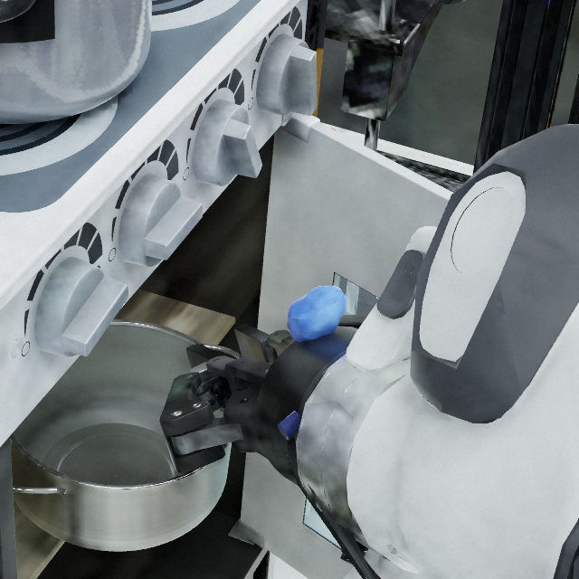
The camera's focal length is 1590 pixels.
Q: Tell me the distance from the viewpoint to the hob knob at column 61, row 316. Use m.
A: 0.635
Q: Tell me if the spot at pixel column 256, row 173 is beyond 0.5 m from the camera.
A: Yes.
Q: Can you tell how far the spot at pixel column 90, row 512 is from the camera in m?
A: 0.755
